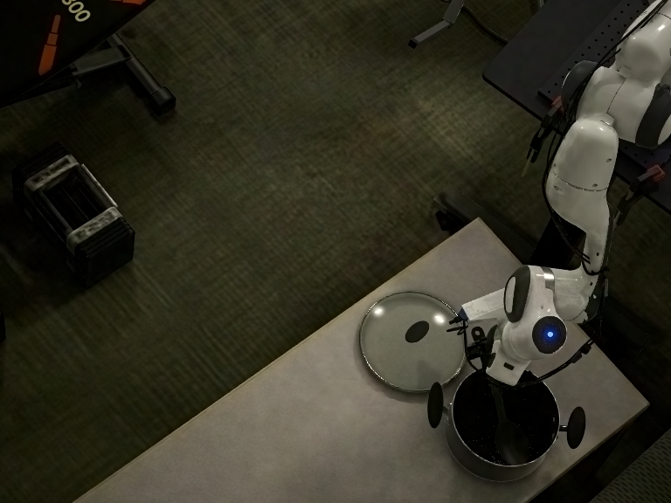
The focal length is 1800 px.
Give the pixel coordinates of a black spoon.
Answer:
(512,449)

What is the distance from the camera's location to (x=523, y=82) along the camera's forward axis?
3817mm

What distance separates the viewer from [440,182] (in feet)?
14.927

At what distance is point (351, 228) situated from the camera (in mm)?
4458

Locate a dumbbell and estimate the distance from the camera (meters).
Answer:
(82, 234), 4.175 meters

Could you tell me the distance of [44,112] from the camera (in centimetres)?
449.9

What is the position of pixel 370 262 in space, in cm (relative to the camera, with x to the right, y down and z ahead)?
(8.7, 2.7, 442.2)

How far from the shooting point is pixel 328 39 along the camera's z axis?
4.705 m

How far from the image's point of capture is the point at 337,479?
3.683 meters

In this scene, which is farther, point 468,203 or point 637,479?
point 468,203

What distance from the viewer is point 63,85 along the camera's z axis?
4.430 m

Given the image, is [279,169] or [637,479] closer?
[637,479]

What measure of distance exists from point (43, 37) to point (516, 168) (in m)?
1.258

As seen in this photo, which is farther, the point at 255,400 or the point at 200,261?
the point at 200,261

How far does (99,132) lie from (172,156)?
7.62 inches

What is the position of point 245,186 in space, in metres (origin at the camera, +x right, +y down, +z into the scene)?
(-0.225, -0.162, 4.475)

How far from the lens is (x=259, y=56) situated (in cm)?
465.4

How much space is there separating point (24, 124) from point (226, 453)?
1212mm

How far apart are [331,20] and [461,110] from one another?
1.384ft
